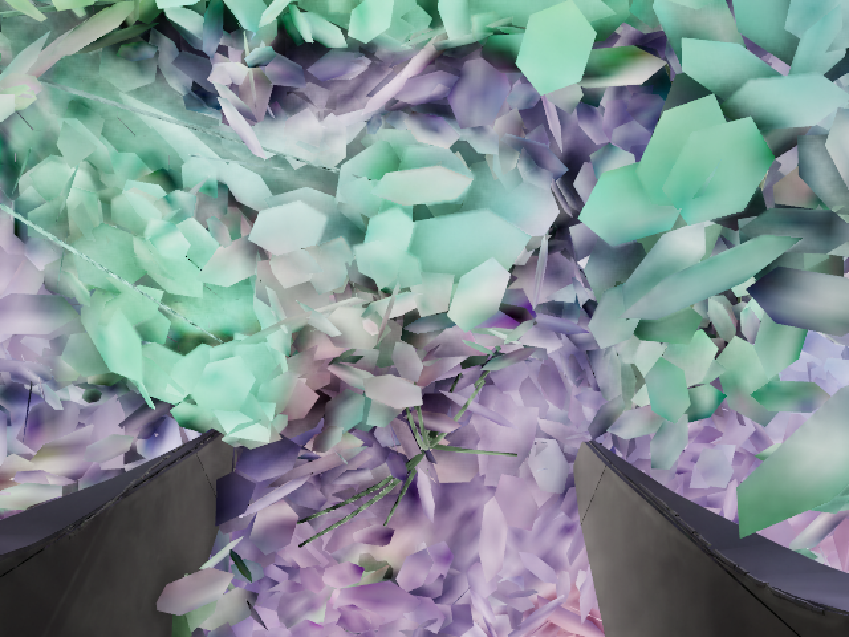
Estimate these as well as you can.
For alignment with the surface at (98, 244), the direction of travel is left.
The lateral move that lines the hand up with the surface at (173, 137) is 0.051 m left.
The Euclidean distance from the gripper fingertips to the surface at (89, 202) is 0.082 m.
